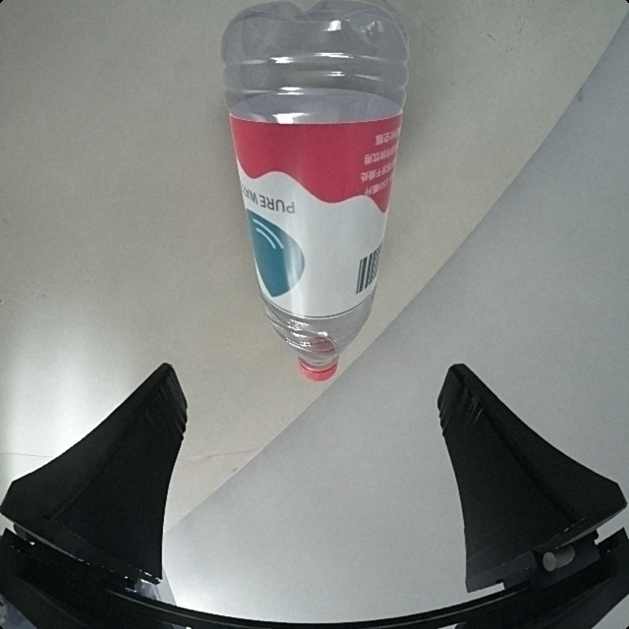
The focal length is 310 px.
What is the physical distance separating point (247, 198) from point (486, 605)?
0.460 feet

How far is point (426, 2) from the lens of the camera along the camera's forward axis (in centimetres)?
8.6

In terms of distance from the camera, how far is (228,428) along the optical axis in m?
0.33

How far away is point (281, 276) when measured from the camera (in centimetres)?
12.3

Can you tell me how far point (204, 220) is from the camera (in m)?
0.14

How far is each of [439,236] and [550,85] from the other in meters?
0.17

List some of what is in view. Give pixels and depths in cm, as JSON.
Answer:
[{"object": "water bottle", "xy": [329, 137], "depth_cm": 7.4}]

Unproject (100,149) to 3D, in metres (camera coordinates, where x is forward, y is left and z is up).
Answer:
(0.092, 0.089, 0.068)

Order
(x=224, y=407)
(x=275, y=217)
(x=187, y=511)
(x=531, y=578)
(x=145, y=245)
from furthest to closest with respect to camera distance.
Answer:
(x=187, y=511)
(x=224, y=407)
(x=145, y=245)
(x=275, y=217)
(x=531, y=578)

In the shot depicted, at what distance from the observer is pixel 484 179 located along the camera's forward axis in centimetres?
19.6

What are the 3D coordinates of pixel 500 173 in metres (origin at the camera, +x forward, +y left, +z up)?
(0.197, -0.151, 0.114)

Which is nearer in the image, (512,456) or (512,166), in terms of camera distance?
(512,456)

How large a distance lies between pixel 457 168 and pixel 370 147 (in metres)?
0.14

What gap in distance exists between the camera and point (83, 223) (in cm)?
11.0

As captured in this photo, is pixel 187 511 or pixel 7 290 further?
pixel 187 511

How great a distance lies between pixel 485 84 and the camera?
0.13 meters

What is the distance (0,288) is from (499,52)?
1.060 ft

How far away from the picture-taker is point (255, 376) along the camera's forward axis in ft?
0.88
